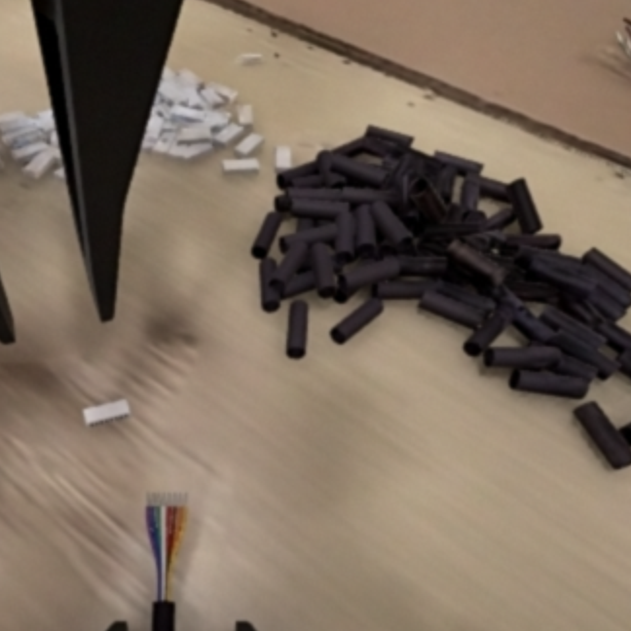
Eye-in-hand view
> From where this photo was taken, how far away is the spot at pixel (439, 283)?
about 200 mm
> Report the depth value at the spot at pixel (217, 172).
about 232 mm
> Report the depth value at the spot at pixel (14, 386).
about 140 mm
